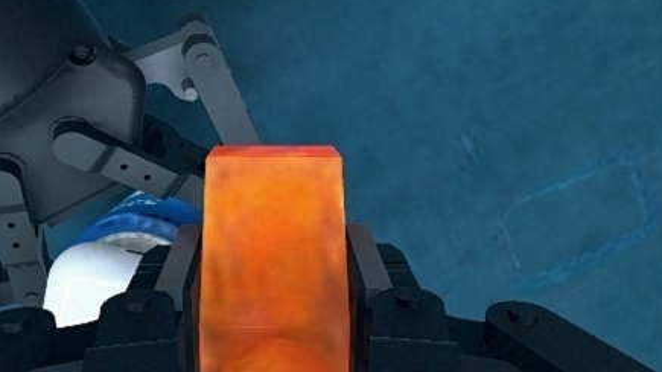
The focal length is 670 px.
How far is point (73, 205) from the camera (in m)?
0.235
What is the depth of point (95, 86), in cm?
21.0
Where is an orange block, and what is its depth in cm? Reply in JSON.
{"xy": [260, 229], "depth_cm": 13.8}
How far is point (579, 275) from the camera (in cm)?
36.4
